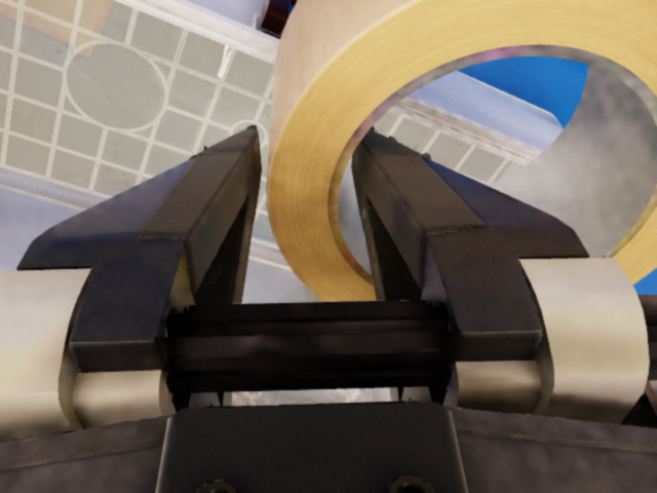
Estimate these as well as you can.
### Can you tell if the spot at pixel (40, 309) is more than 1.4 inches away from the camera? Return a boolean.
true

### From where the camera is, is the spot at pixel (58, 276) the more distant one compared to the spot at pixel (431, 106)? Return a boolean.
false

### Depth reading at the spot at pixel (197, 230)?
3.7 inches

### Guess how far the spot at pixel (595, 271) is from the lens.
3.3 inches

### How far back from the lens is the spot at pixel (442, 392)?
3.8 inches

